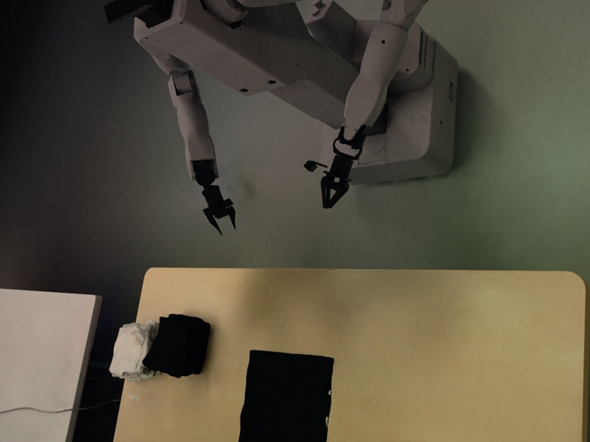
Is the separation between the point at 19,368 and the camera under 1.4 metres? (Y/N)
N
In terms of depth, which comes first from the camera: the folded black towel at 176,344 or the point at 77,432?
the folded black towel at 176,344
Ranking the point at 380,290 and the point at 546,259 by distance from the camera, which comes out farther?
the point at 546,259
